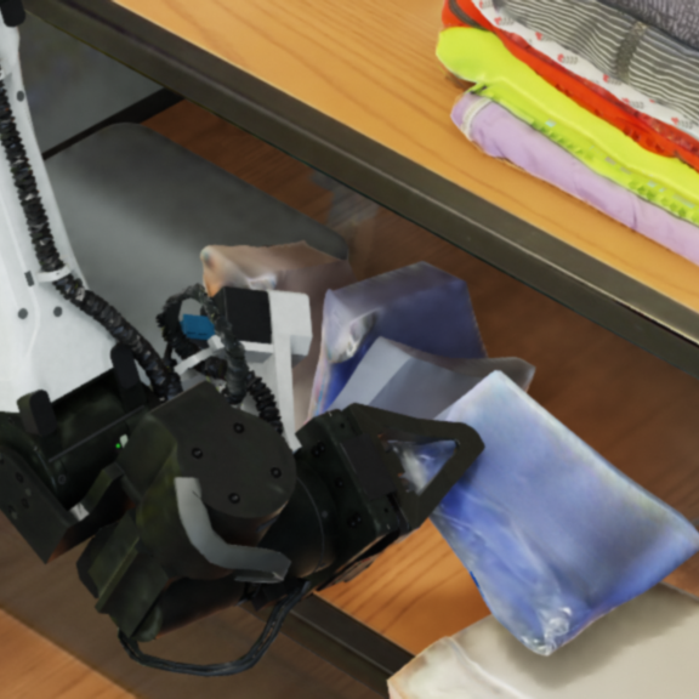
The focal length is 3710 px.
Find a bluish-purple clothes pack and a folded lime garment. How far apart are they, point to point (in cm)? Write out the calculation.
Bluish-purple clothes pack: pixel (579, 539), depth ≈ 182.2 cm
Folded lime garment: pixel (488, 55), depth ≈ 179.6 cm
Gap in the image plane ≈ 24.0 cm
Depth gap = 182.2 − 179.6 = 2.6 cm
Distance = √(gap in the image plane² + depth gap²) = √(24.0² + 2.6²) = 24.1 cm
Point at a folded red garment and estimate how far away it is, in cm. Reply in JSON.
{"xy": [608, 104], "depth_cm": 175.1}
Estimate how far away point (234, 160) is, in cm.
228.5
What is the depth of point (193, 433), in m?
1.65
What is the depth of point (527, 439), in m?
1.83
